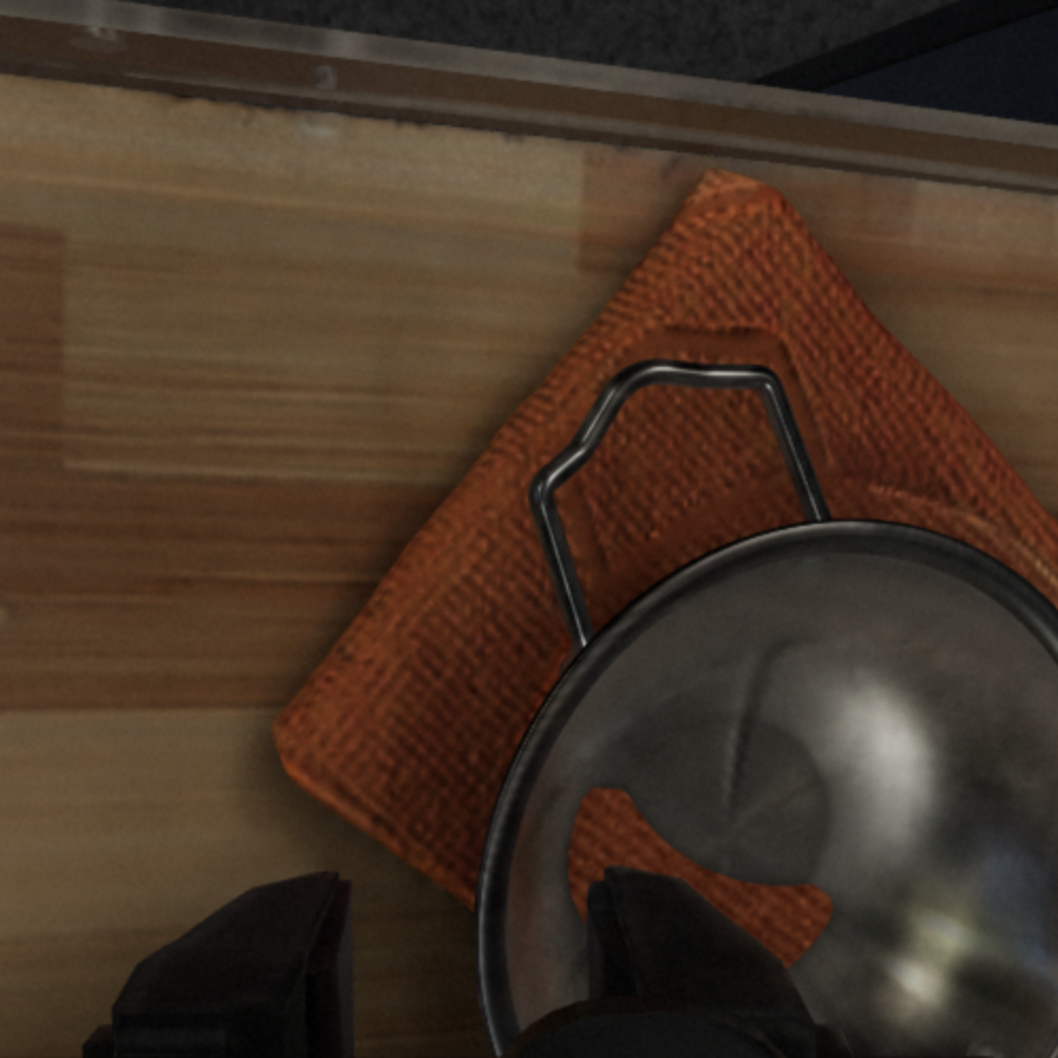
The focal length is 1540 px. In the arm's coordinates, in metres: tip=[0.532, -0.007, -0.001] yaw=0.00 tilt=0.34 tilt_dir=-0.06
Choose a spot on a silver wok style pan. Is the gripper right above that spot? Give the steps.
Silver wok style pan: at (961, 715)
Where the gripper would land: (393, 877)
Gap right in the picture ≈ 0.080 m
Gap up in the picture ≈ 0.021 m
Picture right, in the arm's axes = (cos(yaw), sin(yaw)) = (cos(0.00), sin(0.00)) = (1.000, 0.000)
Picture up, in the arm's axes = (-sin(yaw), cos(yaw)) = (0.000, 1.000)
Move = gap right × picture right + gap up × picture up = 0.080 × (1.000, 0.000) + 0.021 × (0.000, 1.000) = (0.080, 0.021) m
Goal = tip + move = (0.532, -0.007) + (0.080, 0.021) = (0.612, 0.014) m
Length of the move = √(0.080² + 0.021²) = 0.083 m
Lined up (within 0.02 m)? 0.083 ≥ 0.02, so no
